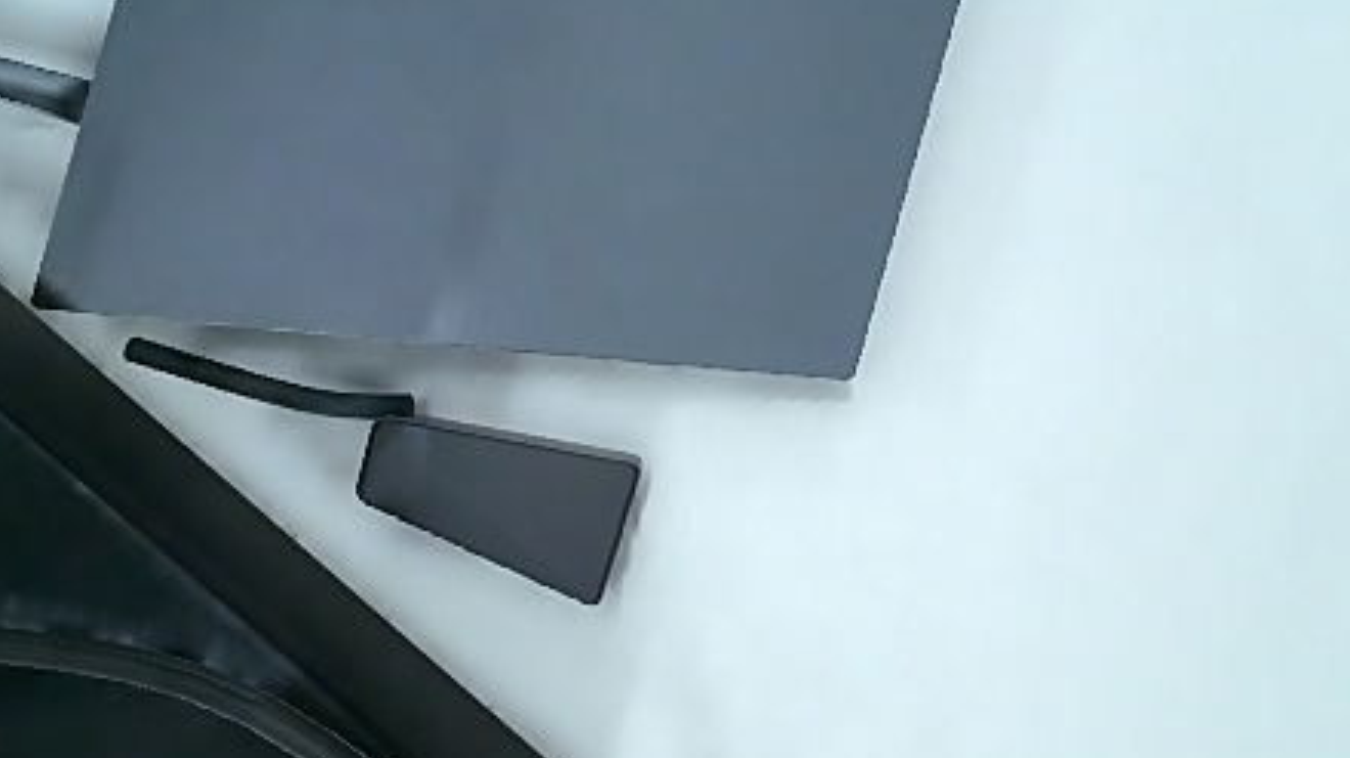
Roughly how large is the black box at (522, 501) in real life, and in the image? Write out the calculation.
Actual span ≈ 5.8 cm
Endpoints: (365, 453), (622, 533)
Span in pixels = √((622 - 365)² + (533 - 453)²) = 269 px
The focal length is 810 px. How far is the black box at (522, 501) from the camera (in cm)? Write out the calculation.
Distance from the camera = focal length × actual span / span in pixels = 810 × 5.8 / 269 = 17.5 cm
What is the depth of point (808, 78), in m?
0.18
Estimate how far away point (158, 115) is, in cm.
16.9
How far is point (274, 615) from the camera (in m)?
0.16
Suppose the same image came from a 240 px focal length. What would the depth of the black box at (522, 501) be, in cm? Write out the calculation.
Distance from the camera = focal length × actual span / span in pixels = 240 × 5.8 / 269 = 5.2 cm
